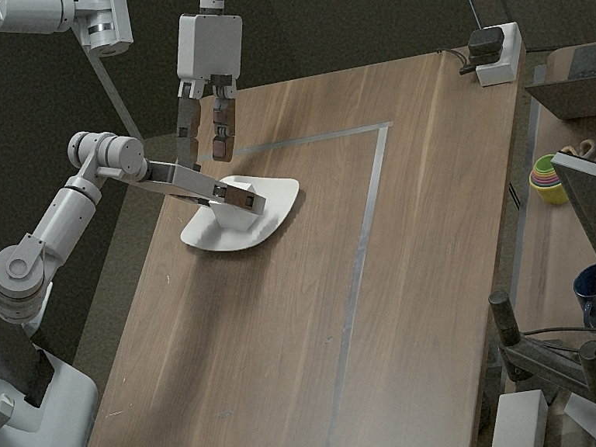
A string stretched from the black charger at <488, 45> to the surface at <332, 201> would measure 0.4 metres.
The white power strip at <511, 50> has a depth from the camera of 4.4 metres.
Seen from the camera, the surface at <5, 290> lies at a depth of 3.7 metres.
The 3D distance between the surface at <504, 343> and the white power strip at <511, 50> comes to 0.9 metres.
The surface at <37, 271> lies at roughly 3.7 metres from the camera.
